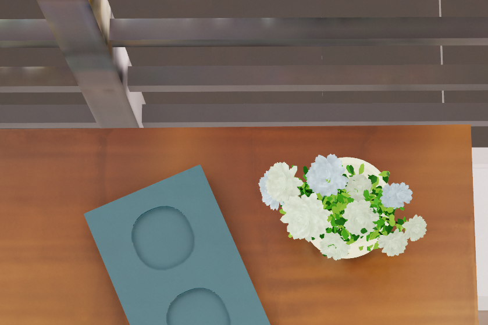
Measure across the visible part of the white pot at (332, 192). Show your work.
True span ≈ 11.6 cm
Edges: (339, 158), (346, 258)
Span in the image = √((346 - 339)² + (258 - 158)²) = 100 px
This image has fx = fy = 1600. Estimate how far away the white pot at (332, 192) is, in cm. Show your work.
Depth = focal length × true span / span in the image = 1600 × 11.6 / 100 = 185.6 cm
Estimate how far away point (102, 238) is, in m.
1.86
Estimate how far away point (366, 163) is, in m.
1.85
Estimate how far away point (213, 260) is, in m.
1.85
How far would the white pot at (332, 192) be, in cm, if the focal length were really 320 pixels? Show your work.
Depth = focal length × true span / span in the image = 320 × 11.6 / 100 = 37.1 cm
